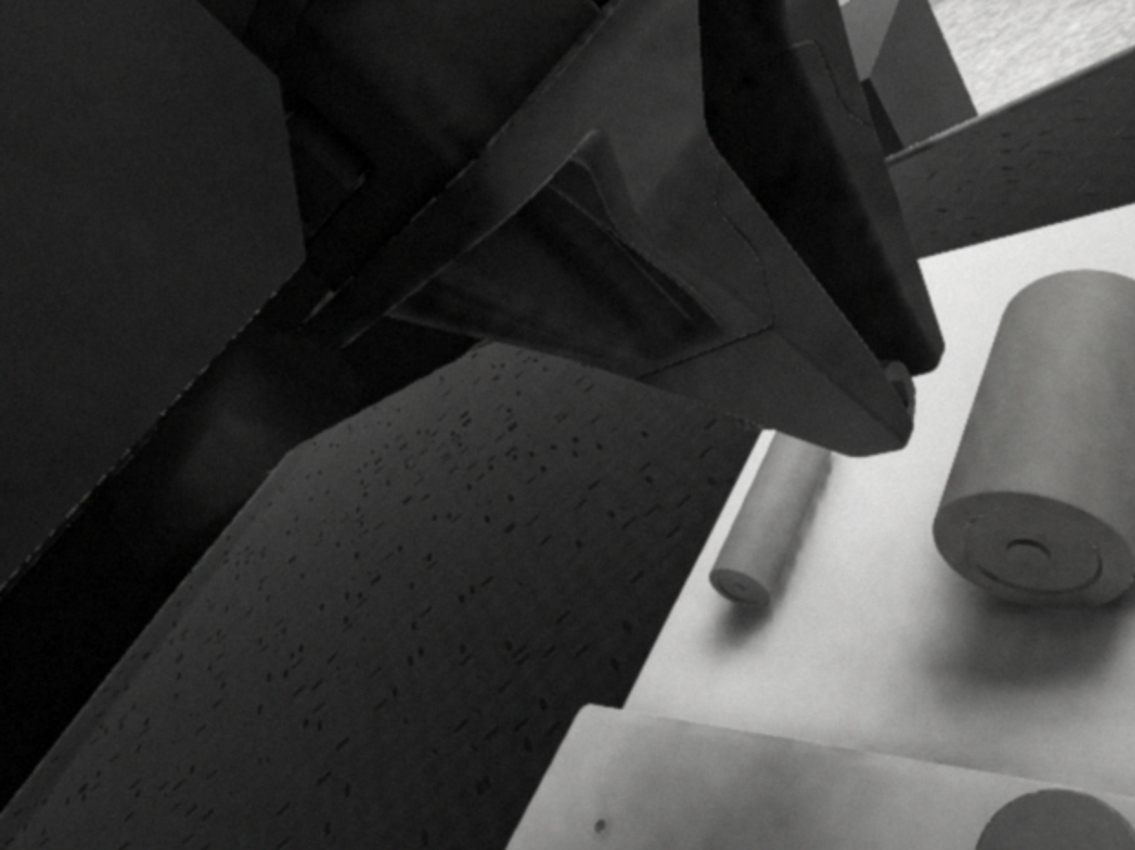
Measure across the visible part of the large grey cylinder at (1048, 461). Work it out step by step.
Real span: about 6.5 cm
Opposite edges: (1024, 604), (1083, 268)
Apparent span = sqrt((1083 - 1024)^2 + (604 - 268)^2) = 341 px
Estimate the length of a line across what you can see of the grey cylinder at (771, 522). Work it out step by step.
Real span: about 1.5 cm
Opposite edges: (740, 509), (798, 533)
Apparent span = sqrt((798 - 740)^2 + (533 - 509)^2) = 63 px
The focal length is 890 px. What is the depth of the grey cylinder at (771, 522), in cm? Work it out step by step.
Distance from the camera = focal length * real span / apparent span = 890 * 1.5 / 63 = 21.2 cm
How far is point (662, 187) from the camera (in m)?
0.09
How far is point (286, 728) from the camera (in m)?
0.32
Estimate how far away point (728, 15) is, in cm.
10.9
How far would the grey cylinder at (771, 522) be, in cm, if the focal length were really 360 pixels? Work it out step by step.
Distance from the camera = focal length * real span / apparent span = 360 * 1.5 / 63 = 8.6 cm
